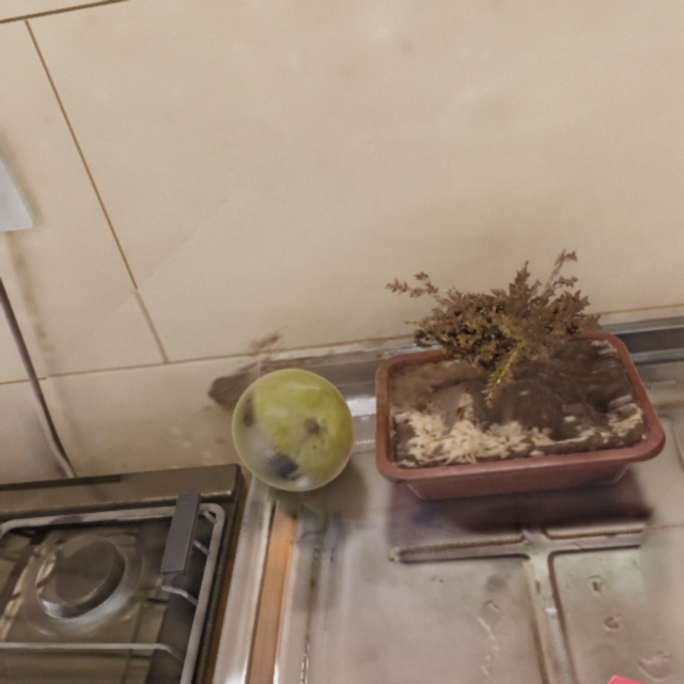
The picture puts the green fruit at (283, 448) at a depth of 59.5 centimeters.
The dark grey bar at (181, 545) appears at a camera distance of 64.9 centimeters.
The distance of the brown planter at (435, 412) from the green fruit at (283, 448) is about 14.4 centimeters.
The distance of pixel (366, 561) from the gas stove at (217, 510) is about 19.0 centimeters.
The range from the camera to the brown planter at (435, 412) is 64.9 centimeters.
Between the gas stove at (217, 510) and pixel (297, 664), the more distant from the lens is the gas stove at (217, 510).
